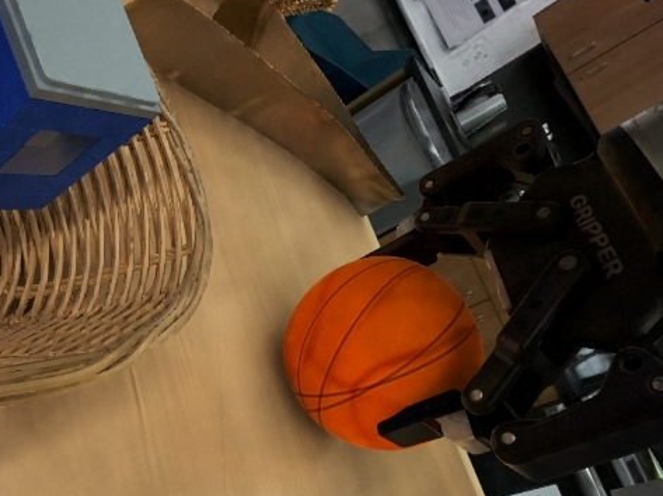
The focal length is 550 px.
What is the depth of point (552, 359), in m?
0.211
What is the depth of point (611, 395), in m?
0.168
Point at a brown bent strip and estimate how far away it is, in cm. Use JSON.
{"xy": [215, 58], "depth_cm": 28.4}
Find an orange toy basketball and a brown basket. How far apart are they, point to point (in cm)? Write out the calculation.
Orange toy basketball: pixel (346, 339), depth ≈ 22.0 cm
Brown basket: pixel (31, 345), depth ≈ 12.1 cm
Offset across the image ≈ 7.9 cm
Depth offset = 22.0 − 12.1 = 9.9 cm
Distance = √(offset across the image² + depth offset²) = √(7.9² + 9.9²) = 12.7 cm
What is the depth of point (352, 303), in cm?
22.5
